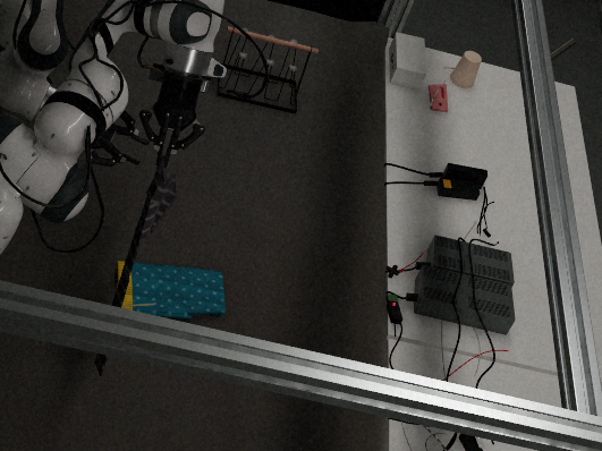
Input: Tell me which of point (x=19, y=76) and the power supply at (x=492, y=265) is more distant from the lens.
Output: The power supply at (x=492, y=265).
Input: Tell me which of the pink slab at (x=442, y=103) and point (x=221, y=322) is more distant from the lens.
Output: The pink slab at (x=442, y=103).
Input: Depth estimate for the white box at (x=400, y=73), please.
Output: Approximately 3.98m.
